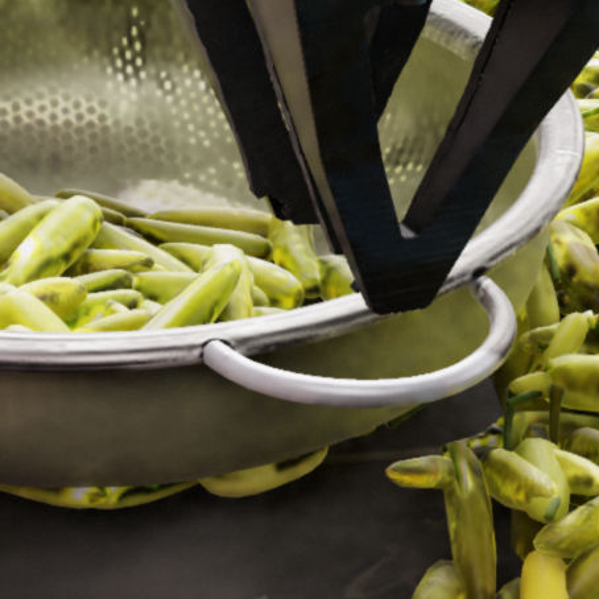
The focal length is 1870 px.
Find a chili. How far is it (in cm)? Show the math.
Pixel: (58, 232)
Endpoints: (34, 228), (71, 265)
Apparent size = sqrt((71 - 34)^2 + (265 - 228)^2) = 52 px
Real size ≈ 1.4 cm
Distance = focal length * real size / apparent size = 1870 * 1.4 / 52 = 50.3 cm
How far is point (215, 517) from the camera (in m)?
0.47
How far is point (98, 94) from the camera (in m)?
0.59
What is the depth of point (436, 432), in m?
0.51
